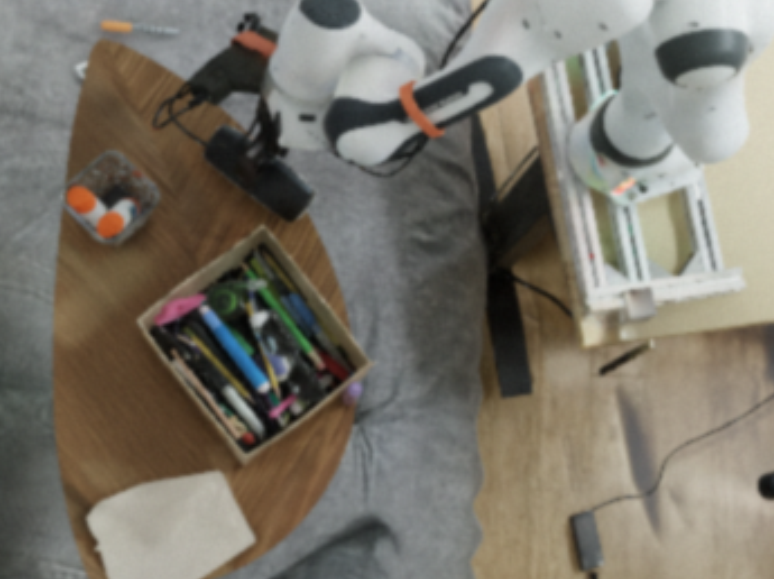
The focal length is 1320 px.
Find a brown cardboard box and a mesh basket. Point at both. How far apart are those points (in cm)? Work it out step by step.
Brown cardboard box: at (312, 299), depth: about 176.2 cm
Mesh basket: at (117, 194), depth: about 179.5 cm
Difference across the image: about 30.6 cm
Depth difference = 179.5 - 176.2 = 3.3 cm
Distance = sqrt(difference across the image^2 + depth difference^2) = sqrt(30.6^2 + 3.3^2) = 30.8 cm
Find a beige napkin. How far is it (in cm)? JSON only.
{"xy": [205, 524], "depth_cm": 171.6}
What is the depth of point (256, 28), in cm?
169.7
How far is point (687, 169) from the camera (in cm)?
213.4
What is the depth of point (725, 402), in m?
2.948
